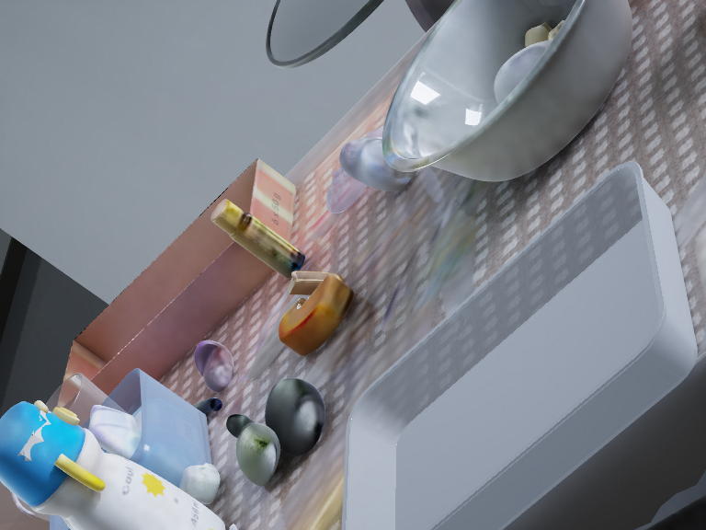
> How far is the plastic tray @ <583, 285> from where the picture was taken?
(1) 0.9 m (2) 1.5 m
2
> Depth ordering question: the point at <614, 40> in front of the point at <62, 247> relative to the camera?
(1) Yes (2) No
1
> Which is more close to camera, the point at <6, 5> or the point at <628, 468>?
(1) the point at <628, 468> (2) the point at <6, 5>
1
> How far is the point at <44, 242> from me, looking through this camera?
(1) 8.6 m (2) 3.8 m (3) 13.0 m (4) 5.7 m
2
